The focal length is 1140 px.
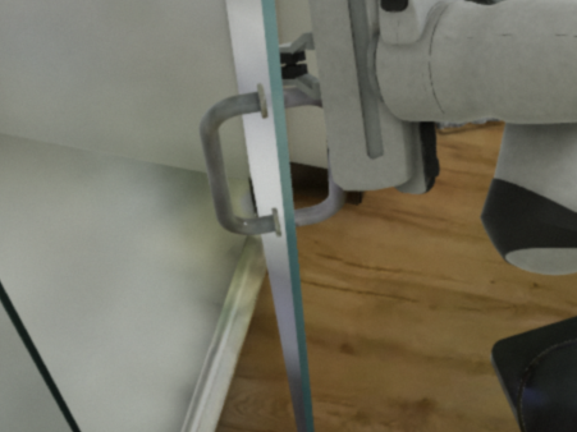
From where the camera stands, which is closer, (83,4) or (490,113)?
(490,113)

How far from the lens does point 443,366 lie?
6.927ft

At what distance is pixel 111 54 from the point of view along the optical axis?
83.50 inches

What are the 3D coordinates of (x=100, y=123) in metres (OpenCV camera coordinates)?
(-0.377, -0.187, 2.325)

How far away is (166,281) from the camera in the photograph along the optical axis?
2.24 meters

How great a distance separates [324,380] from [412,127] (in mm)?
1300

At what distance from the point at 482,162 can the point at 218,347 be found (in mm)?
675

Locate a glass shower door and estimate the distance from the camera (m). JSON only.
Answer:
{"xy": [262, 87], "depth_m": 1.008}

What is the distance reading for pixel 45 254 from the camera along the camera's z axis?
228.5 cm

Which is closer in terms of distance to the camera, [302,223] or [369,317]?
[302,223]

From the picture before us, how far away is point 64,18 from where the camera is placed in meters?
2.07

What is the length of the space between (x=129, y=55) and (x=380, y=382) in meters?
0.76

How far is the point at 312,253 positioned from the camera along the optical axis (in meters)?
2.26

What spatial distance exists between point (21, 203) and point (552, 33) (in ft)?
5.81

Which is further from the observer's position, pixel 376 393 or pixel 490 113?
pixel 376 393

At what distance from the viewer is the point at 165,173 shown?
2.38m

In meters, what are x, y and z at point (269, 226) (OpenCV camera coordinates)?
(-0.020, 0.011, 1.180)

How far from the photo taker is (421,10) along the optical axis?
80.0cm
